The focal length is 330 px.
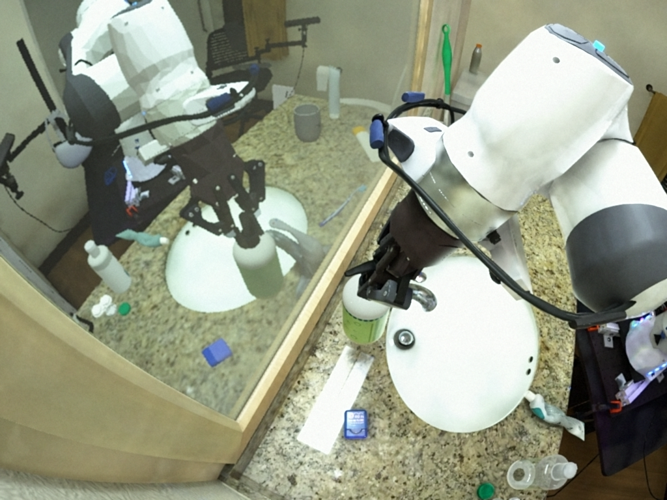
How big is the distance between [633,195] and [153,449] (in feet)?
1.294

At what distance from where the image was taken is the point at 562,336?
1.957 ft

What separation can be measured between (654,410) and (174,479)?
1163mm

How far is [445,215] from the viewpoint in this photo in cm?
19.2

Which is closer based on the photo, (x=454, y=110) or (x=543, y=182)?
(x=543, y=182)

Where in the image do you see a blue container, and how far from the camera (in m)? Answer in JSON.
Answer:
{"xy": [359, 429], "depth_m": 0.498}

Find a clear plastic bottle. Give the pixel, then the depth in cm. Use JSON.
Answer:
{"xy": [525, 478], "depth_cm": 37.5}

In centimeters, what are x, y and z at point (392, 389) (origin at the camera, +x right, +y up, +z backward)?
(10.8, -25.6, -55.6)

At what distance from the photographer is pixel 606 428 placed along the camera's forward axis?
0.543m

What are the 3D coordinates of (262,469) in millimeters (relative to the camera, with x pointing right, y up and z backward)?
(-122, -378, -466)

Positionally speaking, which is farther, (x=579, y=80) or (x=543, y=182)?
(x=543, y=182)

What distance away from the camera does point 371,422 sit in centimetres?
52.0

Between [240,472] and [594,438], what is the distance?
1.682 metres

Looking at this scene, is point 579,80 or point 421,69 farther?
point 421,69

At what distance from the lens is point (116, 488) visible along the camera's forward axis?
17.2 centimetres

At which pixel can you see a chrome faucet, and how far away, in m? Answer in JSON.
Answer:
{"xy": [422, 296], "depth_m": 0.586}

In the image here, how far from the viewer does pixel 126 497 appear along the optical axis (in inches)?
6.68

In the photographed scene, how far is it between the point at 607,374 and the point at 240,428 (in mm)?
901

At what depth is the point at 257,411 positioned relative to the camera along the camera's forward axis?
42.0 centimetres

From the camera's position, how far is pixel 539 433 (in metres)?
0.477
